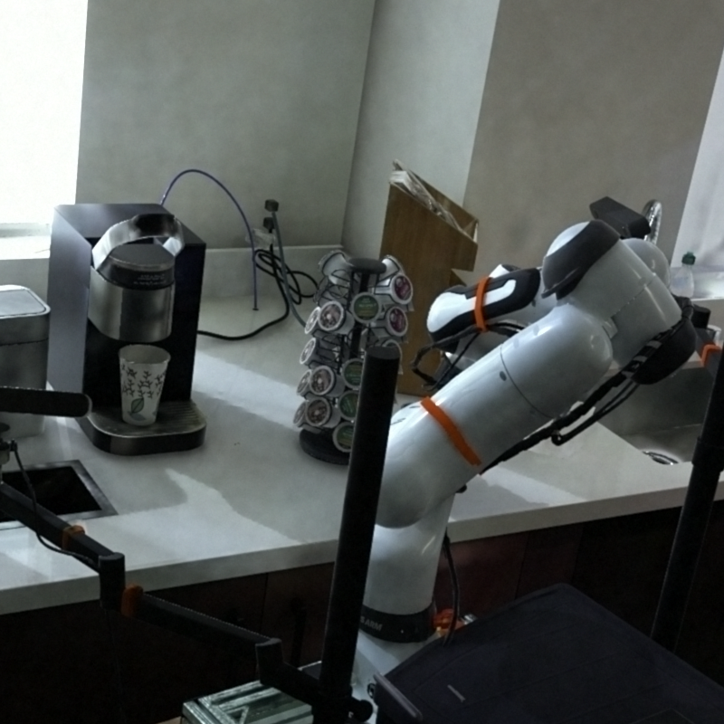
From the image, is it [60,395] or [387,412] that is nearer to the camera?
[387,412]

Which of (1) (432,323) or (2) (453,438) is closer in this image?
(2) (453,438)

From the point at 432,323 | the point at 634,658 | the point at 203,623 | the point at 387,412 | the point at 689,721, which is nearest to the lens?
the point at 387,412

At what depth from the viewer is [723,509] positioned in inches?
100.92

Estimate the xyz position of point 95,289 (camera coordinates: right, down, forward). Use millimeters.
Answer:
(-430, -118, 2214)

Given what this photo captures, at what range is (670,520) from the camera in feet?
8.200

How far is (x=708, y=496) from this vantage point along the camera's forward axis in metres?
1.742

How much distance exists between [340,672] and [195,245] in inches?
41.05

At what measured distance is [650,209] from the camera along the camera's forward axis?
276.5 centimetres

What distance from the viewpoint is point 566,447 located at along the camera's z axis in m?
2.548

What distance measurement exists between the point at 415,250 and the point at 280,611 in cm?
77.3

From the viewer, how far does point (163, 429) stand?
228.6 cm

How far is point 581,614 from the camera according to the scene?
1.833 meters

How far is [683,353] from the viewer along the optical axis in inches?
65.41

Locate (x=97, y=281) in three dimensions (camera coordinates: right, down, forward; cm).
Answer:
(-42.5, -13.0, 220.3)

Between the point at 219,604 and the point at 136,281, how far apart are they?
0.518m

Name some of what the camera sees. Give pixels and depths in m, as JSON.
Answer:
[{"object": "white patterned paper cup", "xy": [142, 376], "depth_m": 2.239}, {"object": "black wire coffee pod rack", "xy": [367, 267], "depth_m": 2.263}]

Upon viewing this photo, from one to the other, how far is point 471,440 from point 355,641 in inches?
13.14
